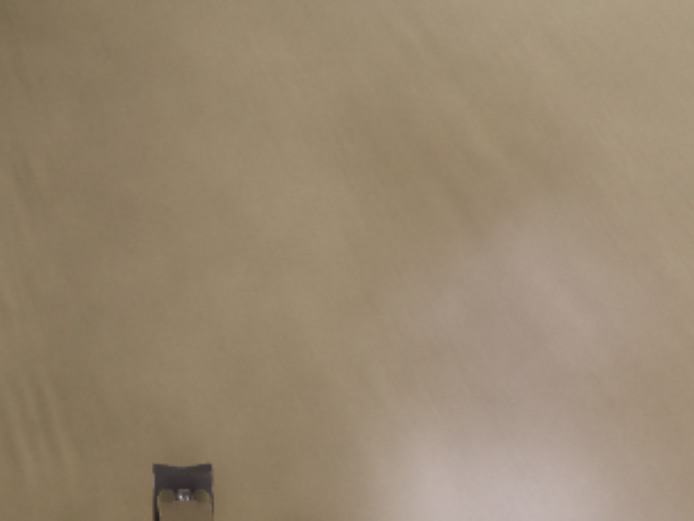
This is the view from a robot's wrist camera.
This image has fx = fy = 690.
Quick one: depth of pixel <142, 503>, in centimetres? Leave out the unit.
15.5

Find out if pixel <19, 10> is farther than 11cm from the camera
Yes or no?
Yes

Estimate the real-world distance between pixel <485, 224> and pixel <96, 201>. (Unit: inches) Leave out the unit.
4.3

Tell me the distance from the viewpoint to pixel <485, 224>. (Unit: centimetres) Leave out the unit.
21.2

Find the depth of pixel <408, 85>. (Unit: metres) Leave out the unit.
0.226

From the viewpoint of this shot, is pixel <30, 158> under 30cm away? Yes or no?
Yes

